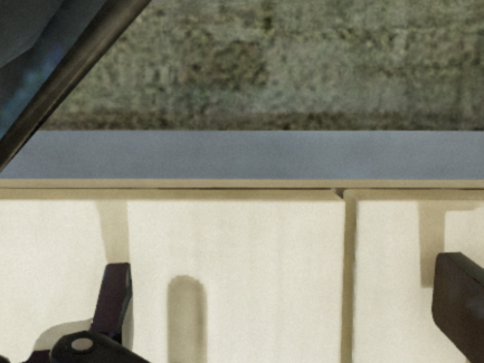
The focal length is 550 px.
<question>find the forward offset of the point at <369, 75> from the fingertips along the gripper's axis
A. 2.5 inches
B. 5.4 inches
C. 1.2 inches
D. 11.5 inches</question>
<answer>D</answer>
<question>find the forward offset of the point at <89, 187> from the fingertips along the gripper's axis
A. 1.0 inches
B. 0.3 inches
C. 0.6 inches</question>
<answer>A</answer>
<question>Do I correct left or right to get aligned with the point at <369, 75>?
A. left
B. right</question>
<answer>B</answer>
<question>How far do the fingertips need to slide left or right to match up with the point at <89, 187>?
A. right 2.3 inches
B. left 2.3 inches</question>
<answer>B</answer>
